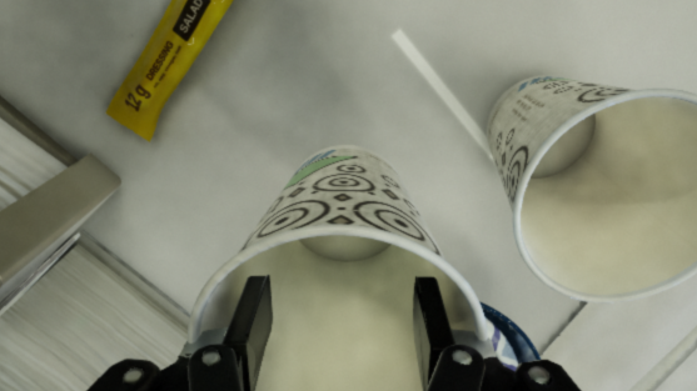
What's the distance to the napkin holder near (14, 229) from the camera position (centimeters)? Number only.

23.3

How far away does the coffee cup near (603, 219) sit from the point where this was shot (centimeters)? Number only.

24.6

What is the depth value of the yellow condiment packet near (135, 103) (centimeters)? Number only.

28.3

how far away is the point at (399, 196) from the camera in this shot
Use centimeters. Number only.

18.2

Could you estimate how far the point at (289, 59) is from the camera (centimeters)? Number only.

28.2

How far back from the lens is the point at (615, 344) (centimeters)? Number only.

35.1

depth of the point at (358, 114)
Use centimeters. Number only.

29.3

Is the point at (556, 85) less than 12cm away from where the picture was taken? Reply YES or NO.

NO

